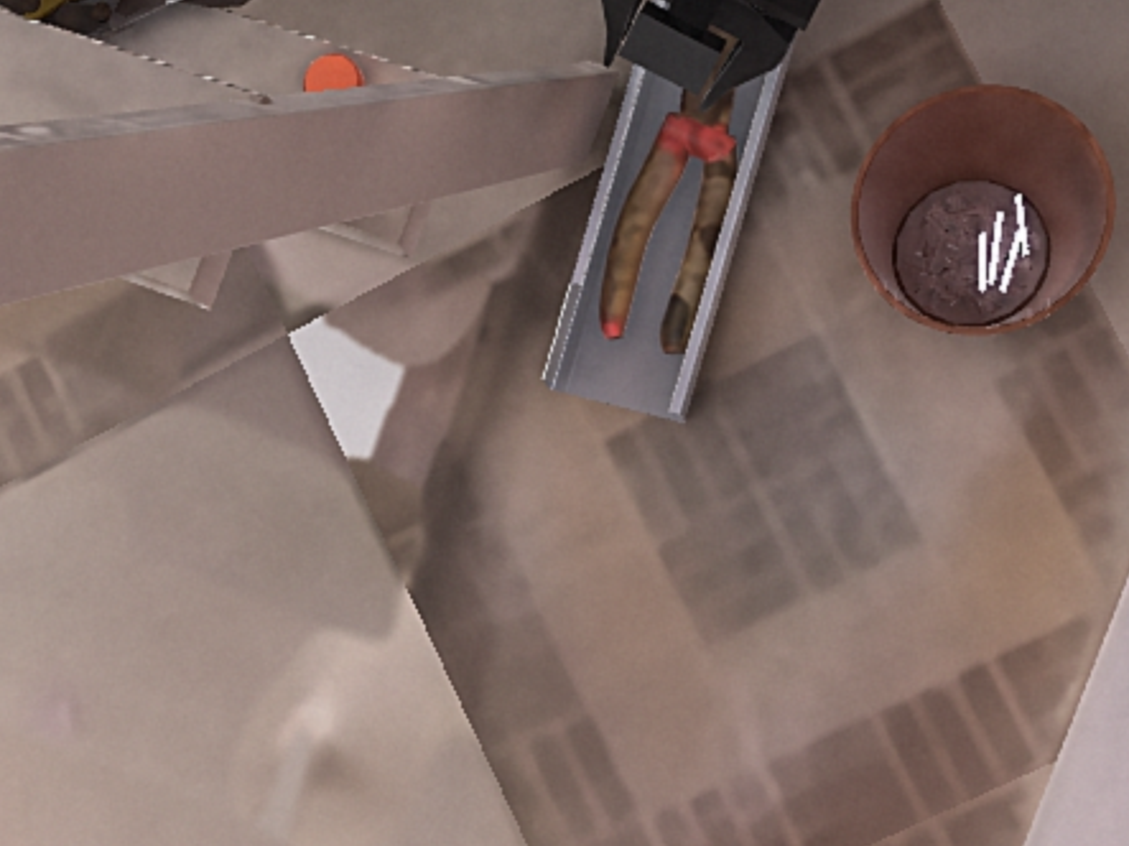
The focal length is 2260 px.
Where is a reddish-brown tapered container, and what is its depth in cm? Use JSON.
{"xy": [1005, 151], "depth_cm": 118.1}
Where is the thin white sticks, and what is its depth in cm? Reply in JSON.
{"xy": [982, 230], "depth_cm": 120.5}
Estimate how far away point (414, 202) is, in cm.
103.6
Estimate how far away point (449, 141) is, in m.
1.050
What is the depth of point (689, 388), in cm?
123.3
